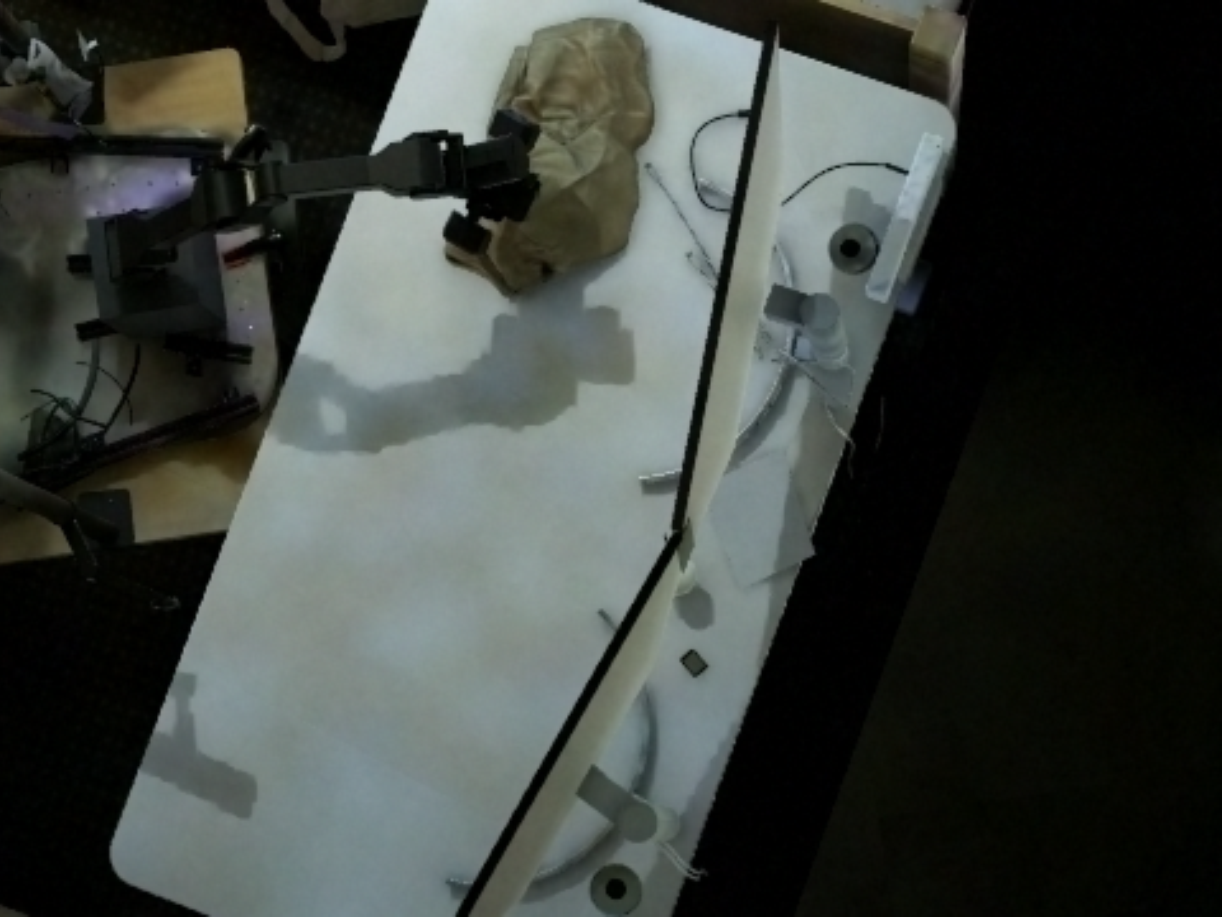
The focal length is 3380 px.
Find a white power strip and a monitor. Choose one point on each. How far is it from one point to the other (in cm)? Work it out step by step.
White power strip: pixel (927, 156), depth ≈ 438.8 cm
Monitor: pixel (640, 821), depth ≈ 399.3 cm
Difference in the image plane ≈ 91.2 cm
Depth difference = 438.8 − 399.3 = 39.5 cm
Total distance = √(difference in the image plane² + depth difference²) = √(91.2² + 39.5²) = 99.4 cm
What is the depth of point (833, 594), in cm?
528.2
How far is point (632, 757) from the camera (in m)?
4.432
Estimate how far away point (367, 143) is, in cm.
556.1
